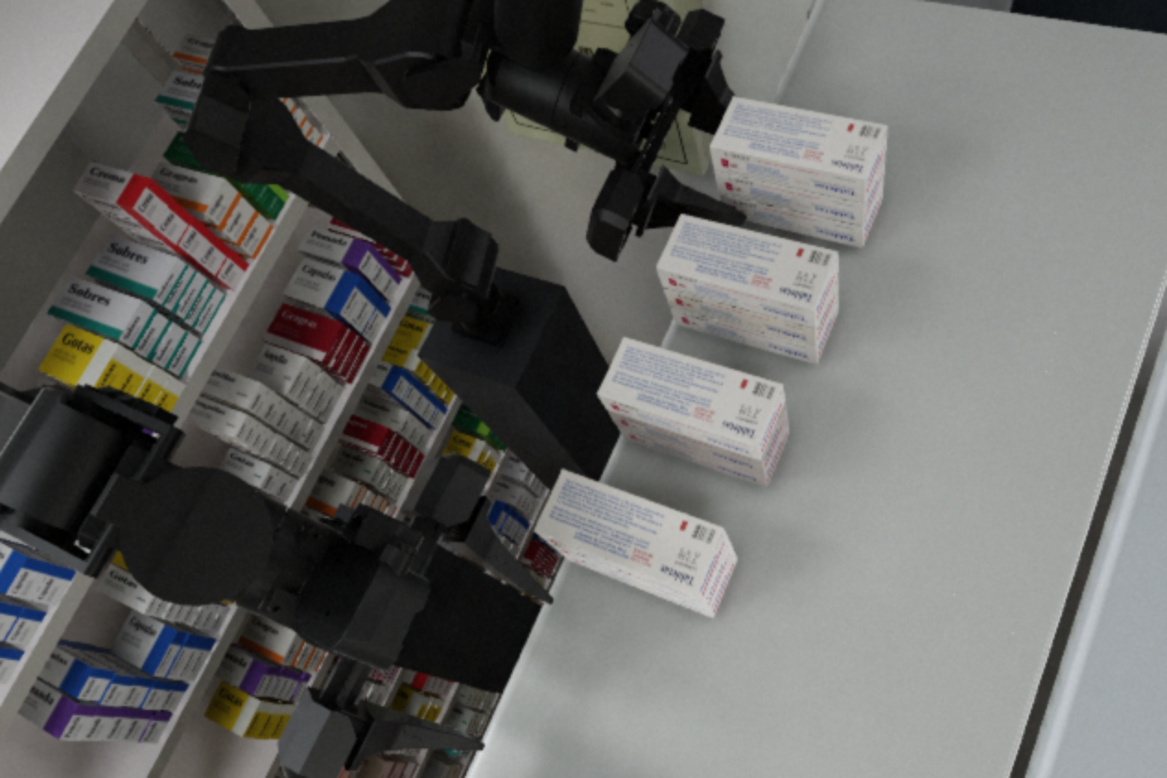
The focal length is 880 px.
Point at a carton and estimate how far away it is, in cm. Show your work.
Pixel: (758, 135)
Endpoints: (717, 132), (879, 165)
Size in pixels = √((879 − 717)² + (165 − 132)²) = 165 px
Actual size ≈ 11.0 cm
Depth = focal length × actual size ÷ size in pixels = 880 × 11.0 ÷ 165 = 58.7 cm
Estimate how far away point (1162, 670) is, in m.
0.500
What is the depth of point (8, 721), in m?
1.091
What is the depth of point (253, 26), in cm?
108.2
